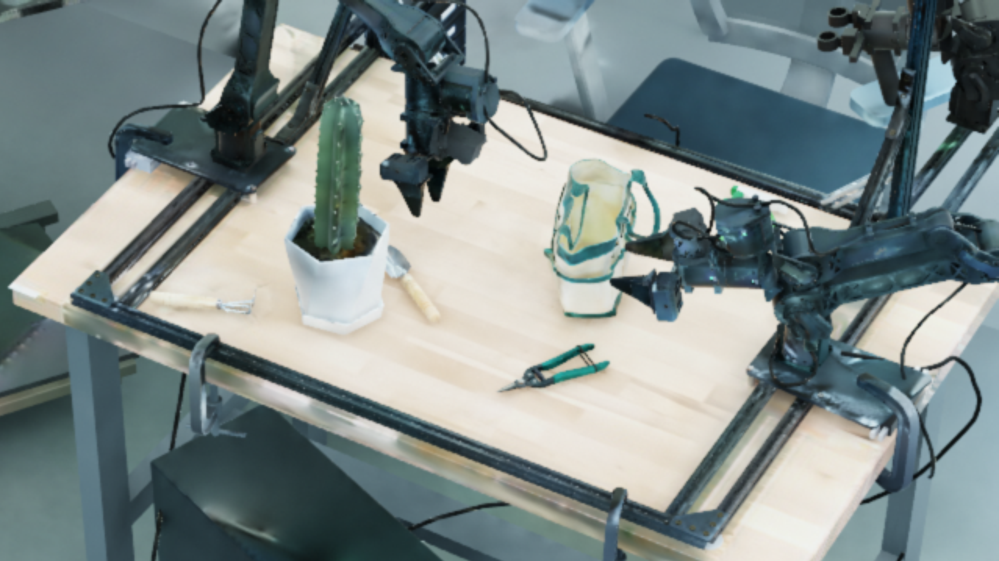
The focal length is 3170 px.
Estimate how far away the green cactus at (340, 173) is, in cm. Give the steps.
True span ≈ 6.4 cm
Edge pixels: (314, 172), (360, 174)
Span in the image = √((360 - 314)² + (174 - 172)²) = 46 px
Depth = focal length × true span / span in the image = 3170 × 6.4 / 46 = 441.0 cm
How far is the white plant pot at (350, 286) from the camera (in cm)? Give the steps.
True span ≈ 13.1 cm
Edge pixels: (291, 270), (384, 270)
Span in the image = 384 - 291 = 93 px
Depth = focal length × true span / span in the image = 3170 × 13.1 / 93 = 446.5 cm
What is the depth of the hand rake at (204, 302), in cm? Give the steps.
True span ≈ 15.4 cm
Edge pixels: (150, 300), (254, 305)
Span in the image = √((254 - 150)² + (305 - 300)²) = 104 px
Depth = focal length × true span / span in the image = 3170 × 15.4 / 104 = 469.4 cm
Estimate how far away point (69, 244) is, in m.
4.605
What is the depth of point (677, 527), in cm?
413.4
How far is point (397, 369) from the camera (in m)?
4.401
